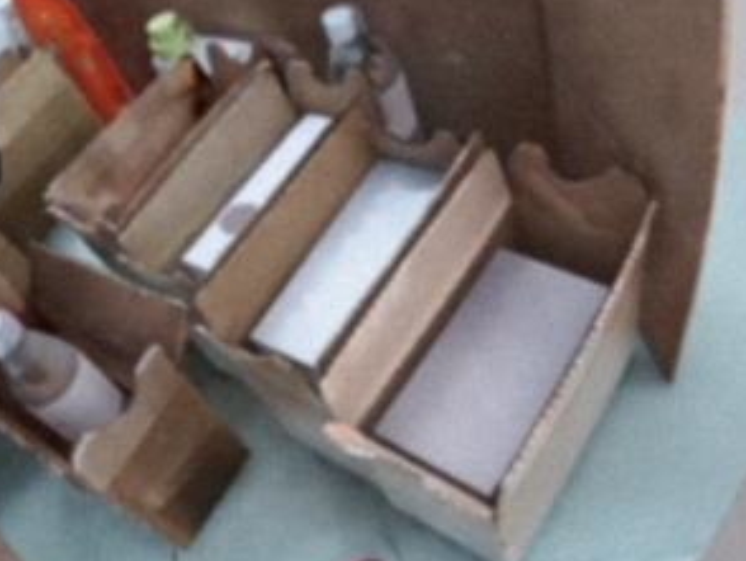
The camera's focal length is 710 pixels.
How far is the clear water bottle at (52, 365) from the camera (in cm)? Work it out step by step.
Actual size ≈ 5.9 cm
Edge pixels: (20, 401), (71, 345)
Apparent size = √((71 − 20)² + (401 − 345)²) = 76 px
Depth = focal length × actual size / apparent size = 710 × 5.9 / 76 = 55.1 cm
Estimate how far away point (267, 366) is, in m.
0.447
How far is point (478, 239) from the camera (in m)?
0.473
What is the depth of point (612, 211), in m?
0.431
